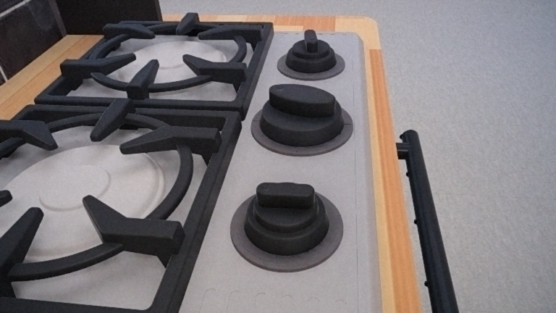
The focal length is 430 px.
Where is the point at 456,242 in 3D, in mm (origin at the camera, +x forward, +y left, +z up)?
(873, -359, -173)

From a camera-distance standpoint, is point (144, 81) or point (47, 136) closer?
point (47, 136)

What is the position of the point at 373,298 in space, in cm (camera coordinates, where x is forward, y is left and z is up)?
(15.9, -3.5, -5.2)

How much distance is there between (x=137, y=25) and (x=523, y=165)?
1016mm

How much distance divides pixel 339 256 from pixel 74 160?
142 millimetres

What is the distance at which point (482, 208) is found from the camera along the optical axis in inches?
37.21

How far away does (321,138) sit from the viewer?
0.747ft

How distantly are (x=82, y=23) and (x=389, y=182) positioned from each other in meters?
0.324

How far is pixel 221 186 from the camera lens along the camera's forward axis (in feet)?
0.687

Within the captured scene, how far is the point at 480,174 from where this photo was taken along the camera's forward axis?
103.3 centimetres

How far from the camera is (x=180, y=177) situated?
194 millimetres

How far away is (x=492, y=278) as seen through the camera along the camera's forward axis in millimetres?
801

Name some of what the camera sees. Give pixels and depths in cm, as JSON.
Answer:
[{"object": "black bar handle", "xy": [415, 168], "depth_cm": 31.8}, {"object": "knob", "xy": [282, 208], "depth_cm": 17.5}]

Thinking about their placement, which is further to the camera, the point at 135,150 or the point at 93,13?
the point at 93,13

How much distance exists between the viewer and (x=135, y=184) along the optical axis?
0.669ft

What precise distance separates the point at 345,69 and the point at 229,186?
0.459ft

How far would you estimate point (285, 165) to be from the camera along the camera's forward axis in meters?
0.220

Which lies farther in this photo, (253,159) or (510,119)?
(510,119)
